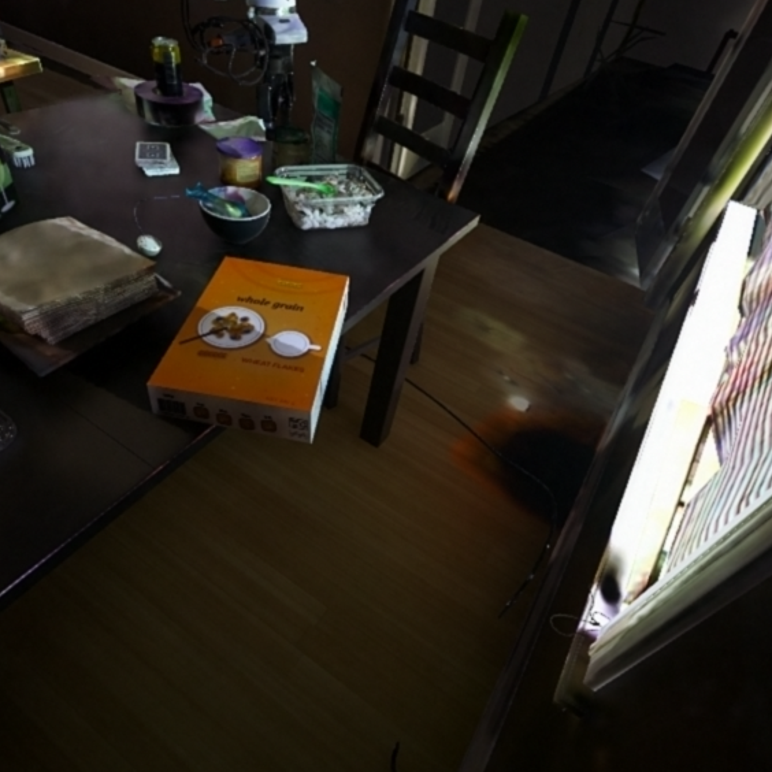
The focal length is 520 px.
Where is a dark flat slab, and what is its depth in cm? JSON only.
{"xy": [49, 356], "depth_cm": 60.8}
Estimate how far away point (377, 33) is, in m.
2.41
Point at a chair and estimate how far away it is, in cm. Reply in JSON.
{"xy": [461, 108], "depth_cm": 135.5}
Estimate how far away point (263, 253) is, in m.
0.89
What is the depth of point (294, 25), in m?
0.92
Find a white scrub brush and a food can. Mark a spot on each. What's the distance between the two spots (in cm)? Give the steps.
White scrub brush: pixel (11, 152), depth ≈ 95.2 cm
Food can: pixel (229, 170), depth ≈ 101.2 cm
Gap across the image ≈ 38.3 cm
Depth gap = 101.2 - 95.2 = 6.0 cm
Total distance = sqrt(gap across the image^2 + depth gap^2) = sqrt(38.3^2 + 6.0^2) = 38.8 cm
